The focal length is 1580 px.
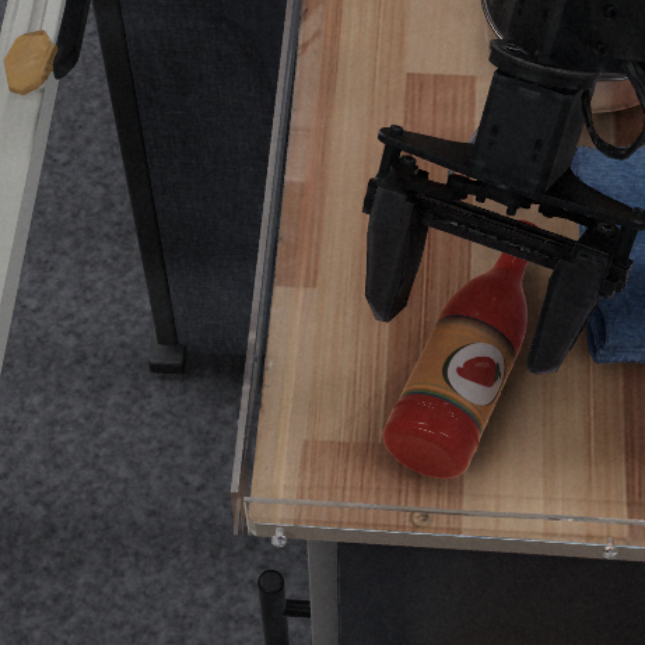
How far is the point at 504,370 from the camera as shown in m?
0.59

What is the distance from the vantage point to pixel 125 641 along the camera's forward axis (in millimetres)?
1189

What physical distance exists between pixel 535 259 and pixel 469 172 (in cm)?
3.9

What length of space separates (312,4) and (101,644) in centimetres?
62.8

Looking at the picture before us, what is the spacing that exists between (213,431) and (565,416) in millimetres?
709

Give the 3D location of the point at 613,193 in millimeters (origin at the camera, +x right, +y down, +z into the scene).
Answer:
(120, -53, 652)

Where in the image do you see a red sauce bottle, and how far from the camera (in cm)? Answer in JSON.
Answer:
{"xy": [475, 356], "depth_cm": 57.9}

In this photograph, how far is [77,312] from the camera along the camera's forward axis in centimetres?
135.1

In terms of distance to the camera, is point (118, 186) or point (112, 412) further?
point (118, 186)

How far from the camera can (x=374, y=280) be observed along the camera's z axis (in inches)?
22.93

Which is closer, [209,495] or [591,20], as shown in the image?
[591,20]

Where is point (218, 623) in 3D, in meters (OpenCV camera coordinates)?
(-0.079, 0.228, 1.196)

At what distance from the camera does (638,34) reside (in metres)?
0.53

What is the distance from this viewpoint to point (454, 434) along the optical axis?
563 mm

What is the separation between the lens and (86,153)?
144.5 centimetres

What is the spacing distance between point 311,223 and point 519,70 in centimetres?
14.9

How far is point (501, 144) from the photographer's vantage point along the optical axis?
0.55 m

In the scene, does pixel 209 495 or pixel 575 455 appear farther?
pixel 209 495
